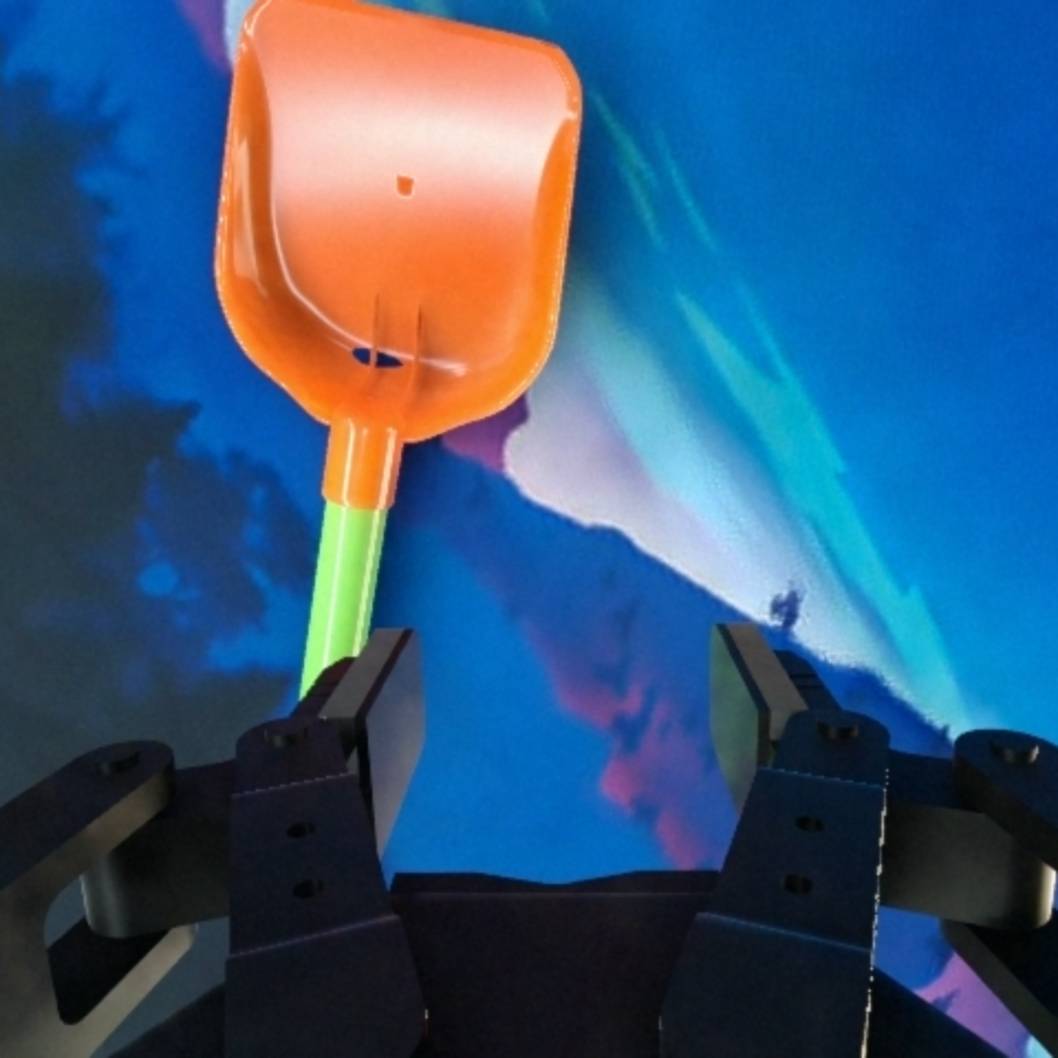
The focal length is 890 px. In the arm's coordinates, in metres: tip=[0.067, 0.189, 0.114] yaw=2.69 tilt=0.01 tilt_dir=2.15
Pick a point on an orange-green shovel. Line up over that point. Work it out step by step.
Orange-green shovel: pixel (386, 190)
Spot straight below the gripper: (567, 496)
Offset right in the picture ≈ -0.049 m
Offset up in the picture ≈ 0.096 m
Picture right, in the arm's axes = (cos(yaw), sin(yaw)) = (cos(2.69), sin(2.69)) = (-0.900, 0.436)
Picture up, in the arm's axes = (-sin(yaw), cos(yaw)) = (-0.436, -0.900)
Move = offset right · picture right + offset up · picture up = -0.049 · (-0.900, 0.436) + 0.096 · (-0.436, -0.900) = (0.002, -0.108) m
Goal = tip + move = (0.067, 0.189) + (0.002, -0.108) = (0.069, 0.081) m
Distance to move = √(0.002² + (-0.108)²) = 0.108 m
Lined up before the move (within 0.02 m)? 0.108 ≥ 0.02, so no
